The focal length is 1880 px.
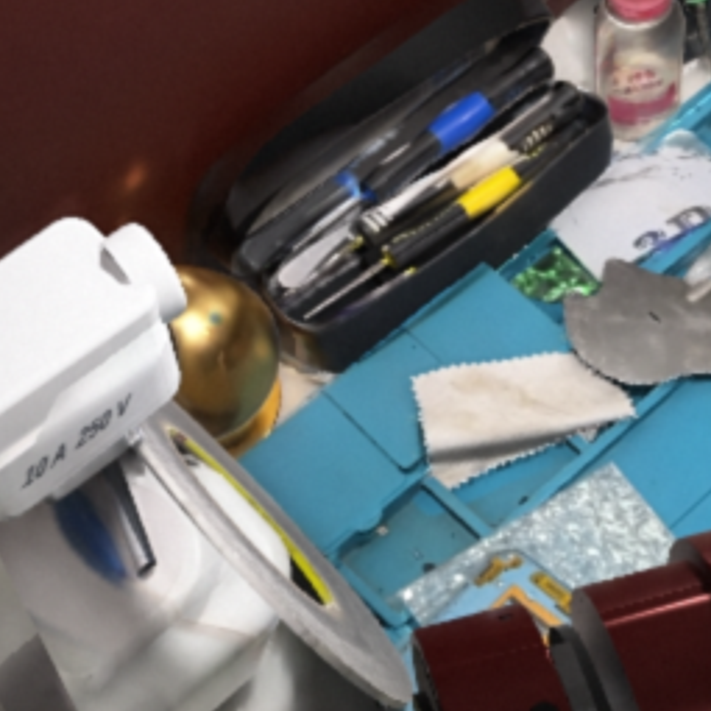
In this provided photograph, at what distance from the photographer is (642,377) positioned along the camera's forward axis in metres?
0.687

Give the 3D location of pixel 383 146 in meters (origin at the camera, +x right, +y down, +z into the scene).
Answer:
(0.011, -0.083, 0.746)

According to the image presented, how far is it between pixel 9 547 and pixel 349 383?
0.149 metres

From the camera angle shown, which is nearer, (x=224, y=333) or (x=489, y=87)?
(x=224, y=333)

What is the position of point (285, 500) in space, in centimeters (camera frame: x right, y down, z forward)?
(-2.5, 5.1, 66.9)

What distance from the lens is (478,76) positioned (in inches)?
30.12

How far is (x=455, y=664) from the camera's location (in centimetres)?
28.6

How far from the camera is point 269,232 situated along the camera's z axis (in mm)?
732

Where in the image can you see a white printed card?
(692, 193)

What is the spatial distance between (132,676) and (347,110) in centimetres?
22.9

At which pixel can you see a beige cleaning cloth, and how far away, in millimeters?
(514, 394), 683 millimeters

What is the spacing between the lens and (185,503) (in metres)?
0.521

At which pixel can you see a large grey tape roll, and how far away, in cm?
[380,676], 57.2 cm

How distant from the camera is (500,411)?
26.71 inches

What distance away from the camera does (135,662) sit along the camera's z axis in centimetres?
58.8

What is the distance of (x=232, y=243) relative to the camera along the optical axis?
688 millimetres

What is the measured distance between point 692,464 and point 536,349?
0.069 meters

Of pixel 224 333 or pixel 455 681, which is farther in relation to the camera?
pixel 224 333

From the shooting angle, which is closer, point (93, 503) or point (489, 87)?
point (93, 503)

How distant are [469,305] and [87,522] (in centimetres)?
18.0
